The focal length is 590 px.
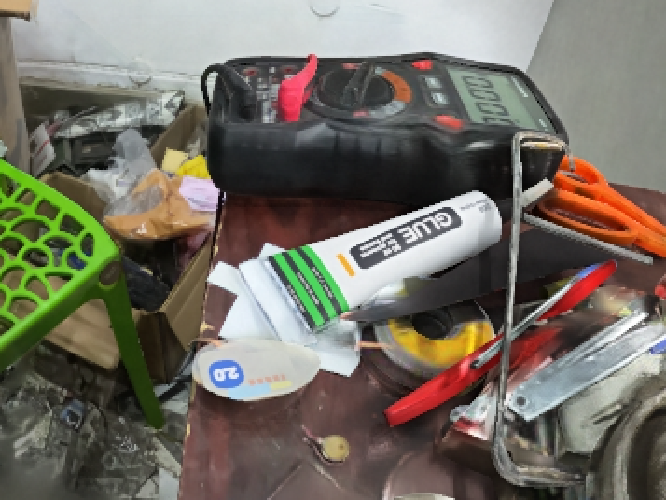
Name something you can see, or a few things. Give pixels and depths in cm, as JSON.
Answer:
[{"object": "multimeter", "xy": [325, 107], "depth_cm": 28.1}, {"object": "orange parcel bag", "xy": [172, 213], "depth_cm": 99.9}, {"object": "white glue tube", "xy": [325, 280], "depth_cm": 24.8}]

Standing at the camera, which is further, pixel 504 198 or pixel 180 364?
pixel 180 364

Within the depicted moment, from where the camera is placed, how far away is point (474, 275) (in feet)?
0.83

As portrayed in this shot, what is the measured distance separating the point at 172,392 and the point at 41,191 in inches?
18.94

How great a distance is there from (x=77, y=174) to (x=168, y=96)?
329 millimetres

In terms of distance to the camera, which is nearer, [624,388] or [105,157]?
[624,388]

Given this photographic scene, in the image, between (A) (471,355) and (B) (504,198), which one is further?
(B) (504,198)

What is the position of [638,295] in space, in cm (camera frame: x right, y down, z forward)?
(14.8, 2.2, 25.7)

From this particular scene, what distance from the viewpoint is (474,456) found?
20.1cm

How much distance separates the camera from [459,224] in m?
0.27

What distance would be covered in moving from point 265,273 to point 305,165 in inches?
2.28

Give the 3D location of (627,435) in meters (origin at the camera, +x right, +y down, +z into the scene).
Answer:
(0.100, 0.065, 0.176)

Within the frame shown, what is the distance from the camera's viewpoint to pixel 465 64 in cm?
33.3

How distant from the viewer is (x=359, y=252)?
0.837 feet

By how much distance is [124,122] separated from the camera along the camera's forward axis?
1.47m

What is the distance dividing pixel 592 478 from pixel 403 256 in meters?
0.12

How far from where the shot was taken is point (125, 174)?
1108mm

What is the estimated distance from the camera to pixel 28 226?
3.611 ft
